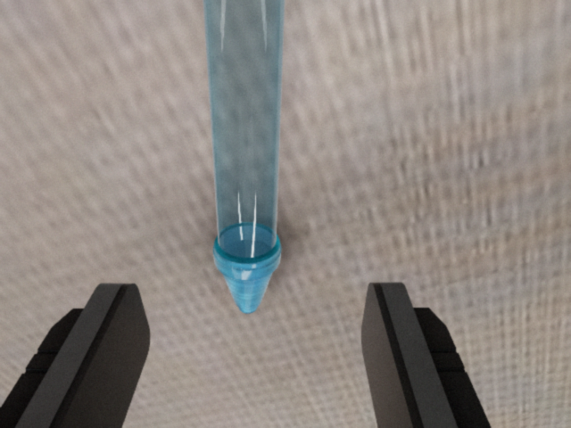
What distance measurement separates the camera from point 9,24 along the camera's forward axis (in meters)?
0.153

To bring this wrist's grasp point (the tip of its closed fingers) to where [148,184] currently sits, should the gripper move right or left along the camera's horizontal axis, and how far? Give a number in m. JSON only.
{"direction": "left", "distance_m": 0.058}

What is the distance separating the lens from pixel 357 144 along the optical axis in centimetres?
18.0

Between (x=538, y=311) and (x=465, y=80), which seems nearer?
(x=465, y=80)

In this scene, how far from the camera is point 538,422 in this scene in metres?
0.308

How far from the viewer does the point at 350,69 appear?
0.532 ft

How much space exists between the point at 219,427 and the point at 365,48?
0.957ft

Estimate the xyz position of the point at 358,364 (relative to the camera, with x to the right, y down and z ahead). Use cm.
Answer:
(4.9, 10.1, 26.8)

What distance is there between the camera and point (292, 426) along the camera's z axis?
0.311m

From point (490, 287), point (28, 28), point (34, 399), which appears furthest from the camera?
point (490, 287)

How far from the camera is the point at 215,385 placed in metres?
0.282

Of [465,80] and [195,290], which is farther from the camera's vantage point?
[195,290]

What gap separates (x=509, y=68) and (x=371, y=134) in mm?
60

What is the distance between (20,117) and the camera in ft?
0.568

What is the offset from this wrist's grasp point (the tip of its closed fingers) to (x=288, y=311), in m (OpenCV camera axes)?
(0.009, 0.034, 0.151)

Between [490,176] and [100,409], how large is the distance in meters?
0.183

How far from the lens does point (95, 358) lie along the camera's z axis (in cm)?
7.0

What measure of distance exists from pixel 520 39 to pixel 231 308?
19.4 cm

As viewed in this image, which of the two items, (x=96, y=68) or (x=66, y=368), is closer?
(x=66, y=368)

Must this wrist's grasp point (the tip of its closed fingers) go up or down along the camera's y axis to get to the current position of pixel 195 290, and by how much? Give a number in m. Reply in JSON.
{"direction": "down", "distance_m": 0.020}

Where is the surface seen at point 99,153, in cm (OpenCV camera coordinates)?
(-8.5, -2.8, 18.3)

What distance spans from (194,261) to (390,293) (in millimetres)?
154

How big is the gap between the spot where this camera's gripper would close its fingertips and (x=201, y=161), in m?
0.112

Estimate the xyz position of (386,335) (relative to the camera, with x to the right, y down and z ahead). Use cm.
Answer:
(1.9, 2.2, 7.3)

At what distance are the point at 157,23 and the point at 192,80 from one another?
2.4cm

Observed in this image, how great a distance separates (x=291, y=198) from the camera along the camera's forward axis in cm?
19.6

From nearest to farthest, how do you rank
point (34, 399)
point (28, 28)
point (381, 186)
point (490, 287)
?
point (34, 399)
point (28, 28)
point (381, 186)
point (490, 287)
